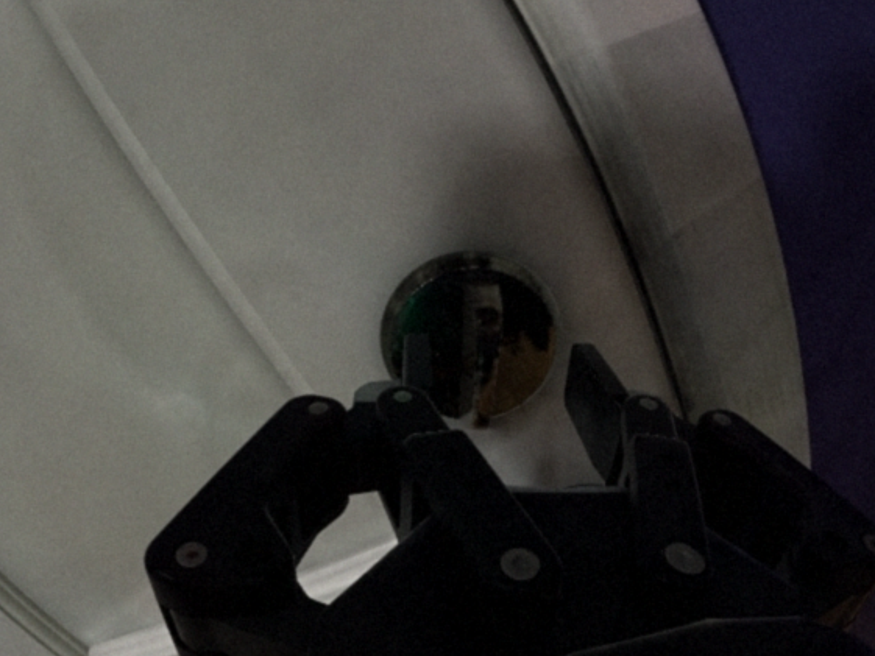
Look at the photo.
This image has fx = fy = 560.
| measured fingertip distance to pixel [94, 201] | 16.1 cm. |
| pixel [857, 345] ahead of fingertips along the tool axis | 2.3 cm. |
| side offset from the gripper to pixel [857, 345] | 16.9 cm right. |
